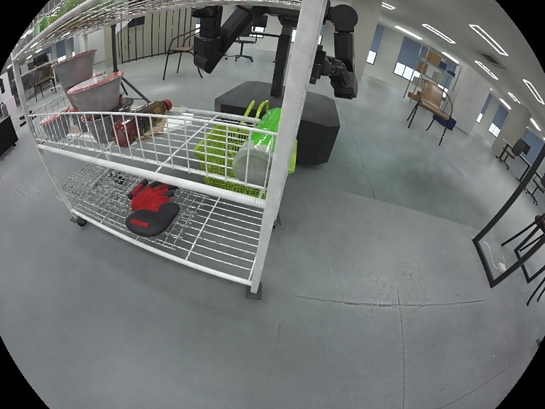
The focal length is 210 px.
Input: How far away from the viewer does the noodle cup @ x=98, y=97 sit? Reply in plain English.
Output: The camera is 24.5cm from the noodle cup @ x=98, y=97.
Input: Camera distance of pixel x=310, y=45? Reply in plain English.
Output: 13.1cm from the camera.
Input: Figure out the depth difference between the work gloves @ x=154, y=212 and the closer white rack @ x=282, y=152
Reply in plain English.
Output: The work gloves @ x=154, y=212 sit 29.4cm further back.
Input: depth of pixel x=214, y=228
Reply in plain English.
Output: That's 67.1cm.
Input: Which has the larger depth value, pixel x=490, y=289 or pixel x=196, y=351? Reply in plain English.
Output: Pixel x=490, y=289.
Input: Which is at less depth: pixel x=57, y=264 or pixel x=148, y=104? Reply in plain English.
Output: Pixel x=148, y=104 is closer.
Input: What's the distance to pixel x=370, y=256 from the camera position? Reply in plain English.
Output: Close to 68.0cm.
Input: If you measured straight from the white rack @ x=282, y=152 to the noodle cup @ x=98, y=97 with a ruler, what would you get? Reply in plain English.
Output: I get 35.0cm.
